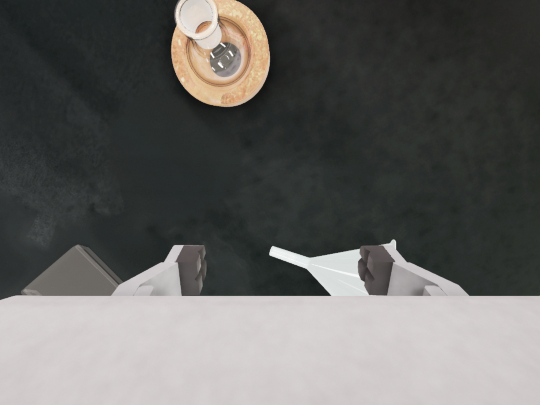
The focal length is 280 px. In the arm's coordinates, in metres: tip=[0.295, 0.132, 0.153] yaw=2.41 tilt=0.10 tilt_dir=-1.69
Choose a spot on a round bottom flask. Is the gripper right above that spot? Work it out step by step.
Round bottom flask: pixel (218, 35)
Spot straight below the gripper: (280, 187)
Error right in the image: about -0.042 m
Error up in the image: about 0.117 m
Image right, in the arm's axes = (cos(yaw), sin(yaw)) = (cos(2.41), sin(2.41)) = (-0.744, 0.668)
Image up, in the arm's axes = (-sin(yaw), cos(yaw)) = (-0.668, -0.744)
Move = error right * image right + error up * image up = -0.042 * (-0.744, 0.668) + 0.117 * (-0.668, -0.744) = (-0.047, -0.115) m
Target = tip + move = (0.295, 0.132) + (-0.047, -0.115) = (0.248, 0.017) m
Distance to move = sqrt((-0.047)^2 + (-0.115)^2) = 0.124 m
Lined up (within 0.02 m)? 0.124 >= 0.02, so no
